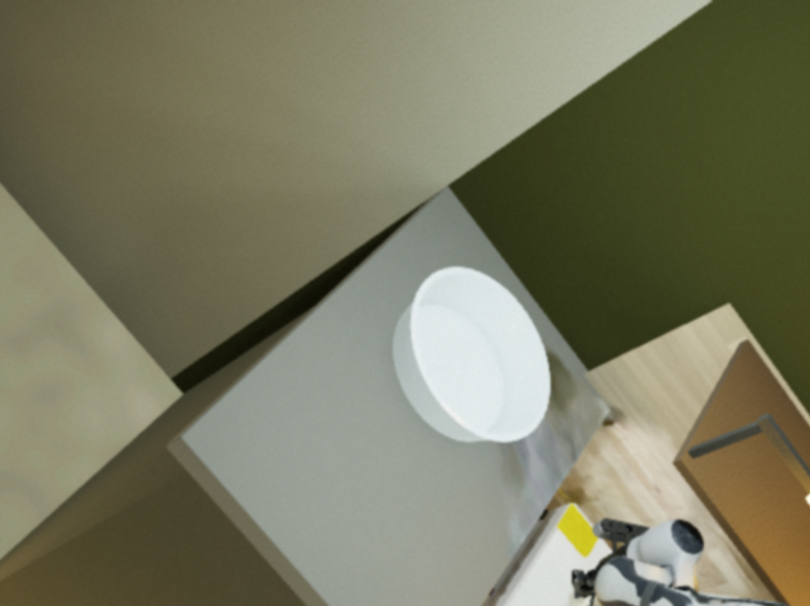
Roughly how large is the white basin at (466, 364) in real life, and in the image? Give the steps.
Actual span ≈ 31.5 cm
Opposite edges: (412, 302), (536, 426)
Apparent span = √((536 - 412)² + (426 - 302)²) = 175 px
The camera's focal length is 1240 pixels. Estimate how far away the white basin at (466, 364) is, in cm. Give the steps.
Distance = focal length · actual span / apparent span = 1240 · 31.5 / 175 = 223.2 cm
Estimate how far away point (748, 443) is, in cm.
216.5
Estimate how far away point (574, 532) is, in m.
2.616
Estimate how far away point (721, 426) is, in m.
2.123
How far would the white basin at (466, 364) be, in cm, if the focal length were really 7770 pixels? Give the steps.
Distance = focal length · actual span / apparent span = 7770 · 31.5 / 175 = 1398.6 cm
